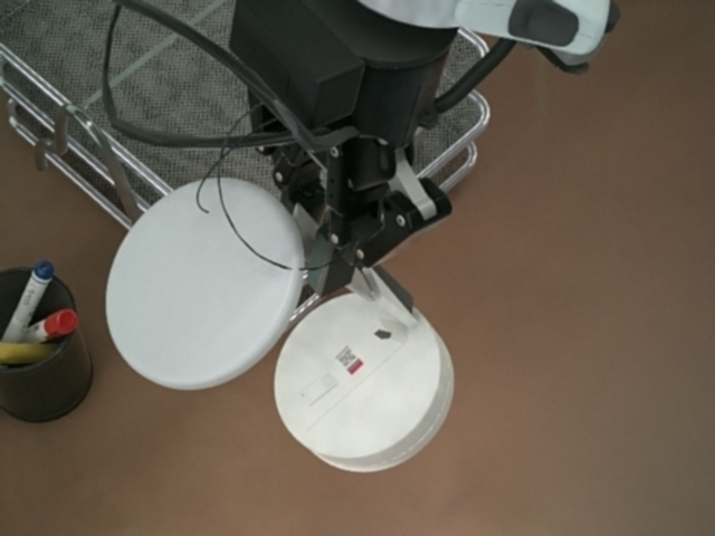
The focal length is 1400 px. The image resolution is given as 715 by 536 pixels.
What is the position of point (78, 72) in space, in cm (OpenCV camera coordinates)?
(-22.4, -15.8, 112.3)

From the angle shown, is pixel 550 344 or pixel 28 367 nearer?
pixel 28 367

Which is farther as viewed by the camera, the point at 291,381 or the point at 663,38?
the point at 663,38

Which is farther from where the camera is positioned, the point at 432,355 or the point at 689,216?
the point at 689,216

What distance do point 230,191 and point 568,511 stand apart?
0.469 metres

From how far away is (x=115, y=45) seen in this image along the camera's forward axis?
3.728 feet

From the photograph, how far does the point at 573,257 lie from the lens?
3.892 ft

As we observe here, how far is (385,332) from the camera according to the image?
89.3 cm

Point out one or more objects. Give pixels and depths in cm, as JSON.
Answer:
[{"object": "blue capped white marker", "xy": [41, 278], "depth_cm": 104.6}]

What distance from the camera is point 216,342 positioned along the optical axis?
703 mm

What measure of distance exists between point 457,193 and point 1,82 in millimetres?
395

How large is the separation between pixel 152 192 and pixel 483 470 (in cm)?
34.8

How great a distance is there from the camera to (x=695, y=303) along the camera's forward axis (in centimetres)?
116.4

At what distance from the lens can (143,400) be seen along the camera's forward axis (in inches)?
44.08

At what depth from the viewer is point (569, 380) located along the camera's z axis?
1129mm

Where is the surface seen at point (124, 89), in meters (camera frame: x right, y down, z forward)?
(-0.186, -0.142, 1.114)

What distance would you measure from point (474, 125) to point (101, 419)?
0.383m

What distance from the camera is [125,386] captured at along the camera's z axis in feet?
3.692
